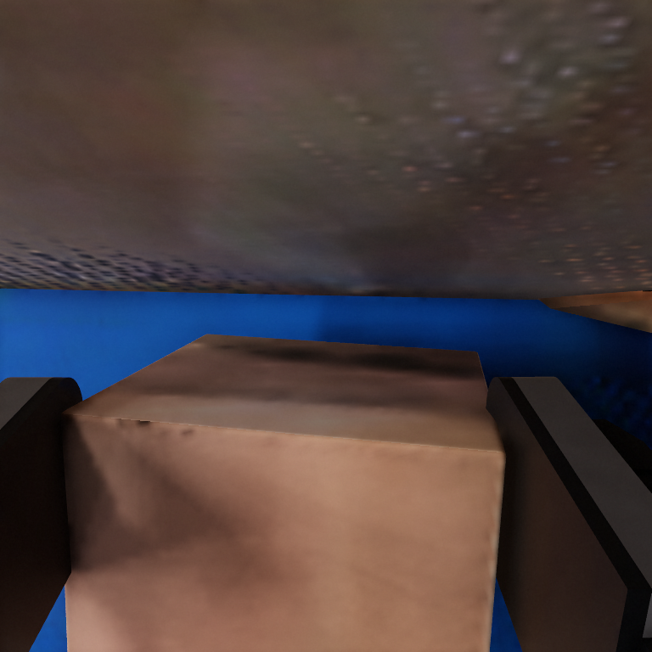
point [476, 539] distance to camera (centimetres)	7
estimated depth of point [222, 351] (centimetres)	11
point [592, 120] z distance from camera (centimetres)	7
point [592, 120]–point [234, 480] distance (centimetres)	6
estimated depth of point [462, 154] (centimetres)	8
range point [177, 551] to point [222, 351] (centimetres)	4
